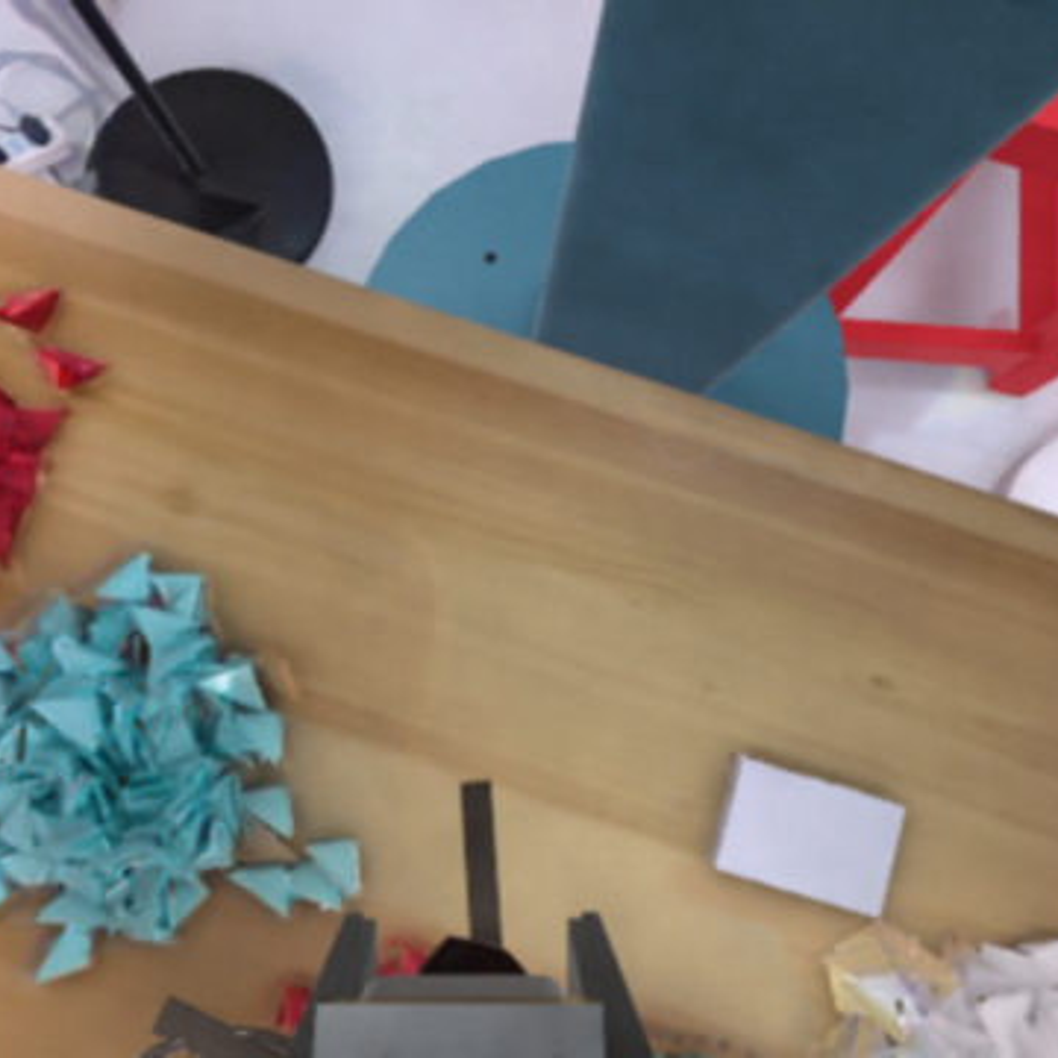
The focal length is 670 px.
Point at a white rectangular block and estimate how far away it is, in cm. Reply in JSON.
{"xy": [774, 839], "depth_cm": 25.0}
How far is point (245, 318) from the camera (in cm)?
27.6
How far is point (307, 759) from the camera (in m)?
0.26
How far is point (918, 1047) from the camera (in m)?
0.24
